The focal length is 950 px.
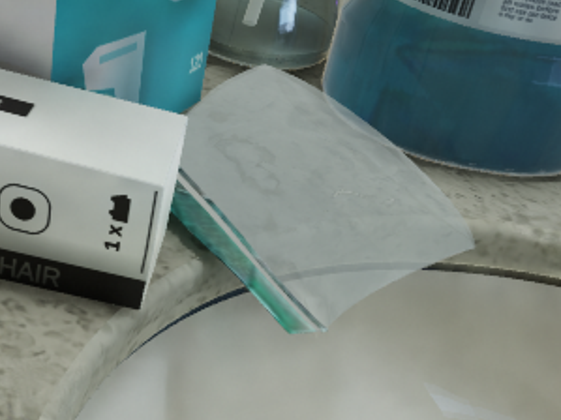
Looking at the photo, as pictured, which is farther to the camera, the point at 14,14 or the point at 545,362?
the point at 545,362

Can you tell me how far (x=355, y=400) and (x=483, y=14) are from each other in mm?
153

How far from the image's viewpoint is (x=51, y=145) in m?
0.24

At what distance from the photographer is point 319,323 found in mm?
269

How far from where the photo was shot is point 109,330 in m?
0.25

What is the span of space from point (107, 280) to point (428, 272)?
0.15 meters

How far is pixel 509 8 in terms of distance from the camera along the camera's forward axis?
345mm

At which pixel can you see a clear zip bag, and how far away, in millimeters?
(280,216), 305 millimeters

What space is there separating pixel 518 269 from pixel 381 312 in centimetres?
5.4

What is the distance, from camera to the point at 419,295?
371 millimetres

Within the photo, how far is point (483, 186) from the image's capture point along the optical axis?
1.216ft

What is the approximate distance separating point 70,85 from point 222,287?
7.9 centimetres

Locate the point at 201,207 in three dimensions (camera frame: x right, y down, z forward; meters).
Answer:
(-0.026, -0.001, 0.306)

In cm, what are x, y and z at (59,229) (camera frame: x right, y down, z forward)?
(-5.8, 0.5, 24.7)

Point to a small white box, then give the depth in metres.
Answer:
(25, 184), 0.241 metres

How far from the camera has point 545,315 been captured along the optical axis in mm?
384

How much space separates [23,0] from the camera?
265 millimetres
